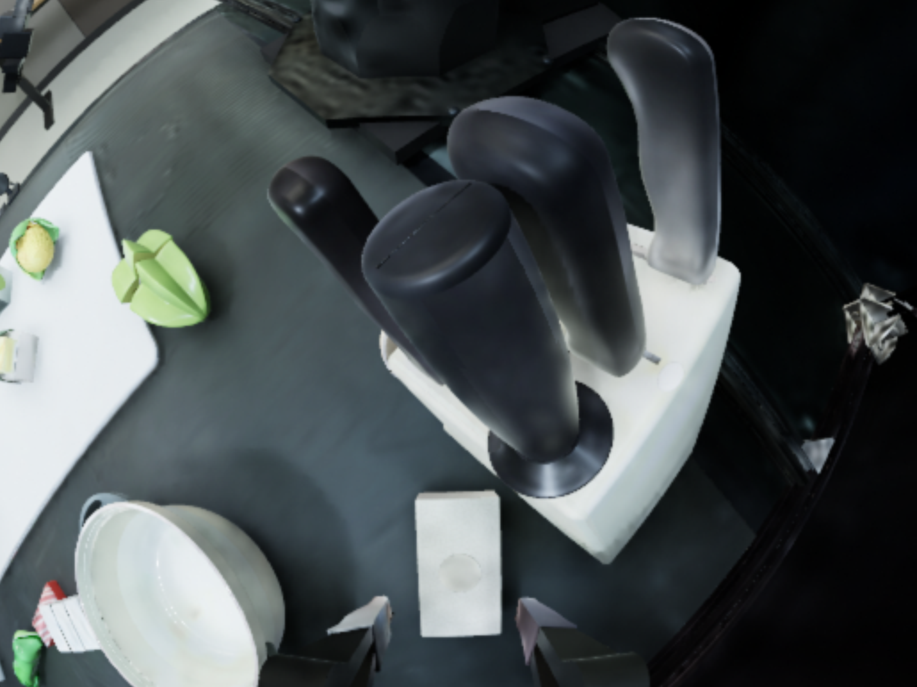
Could you estimate how far the yellow sushi at [13, 365] is from the camera? Approximately 17 cm
Gripper pointing at the rectangular block at [447, 561] with under 0.7 cm of offset from its axis? Yes or no? No
How far is the yellow sushi at [13, 365] laterally from where the fingertips are? Left 34 cm
Say whether the cream container at [162, 623] is less than 10 cm from the pincer tips. Yes or no? No
State the lateral offset of the point at [292, 278] with respect to the gripper tips. Left 9 cm
Please say if the point at [795, 130] is on the left or right of the tool. Right
In camera terms, does the TCP go up or down to point at the yellow sushi at [13, 365]? Up
